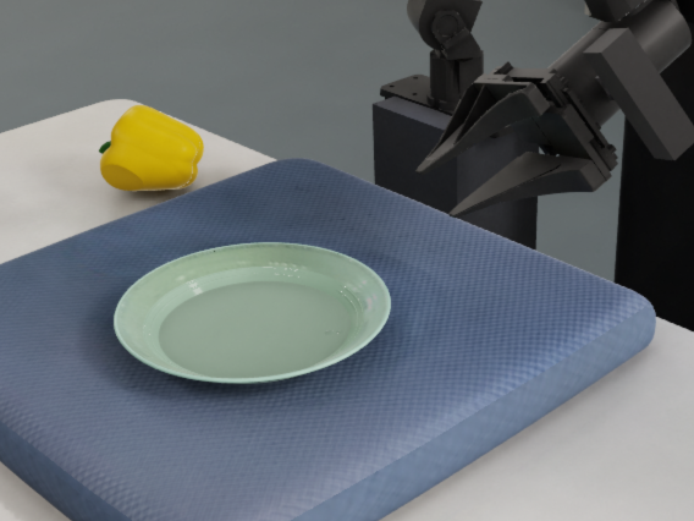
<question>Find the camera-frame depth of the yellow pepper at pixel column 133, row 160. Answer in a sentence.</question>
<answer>The yellow pepper at pixel column 133, row 160 sits about 1.25 m away.</answer>
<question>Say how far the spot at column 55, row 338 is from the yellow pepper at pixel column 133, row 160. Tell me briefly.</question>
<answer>About 0.34 m.</answer>
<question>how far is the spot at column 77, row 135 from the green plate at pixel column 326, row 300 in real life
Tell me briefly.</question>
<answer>Roughly 0.58 m.</answer>
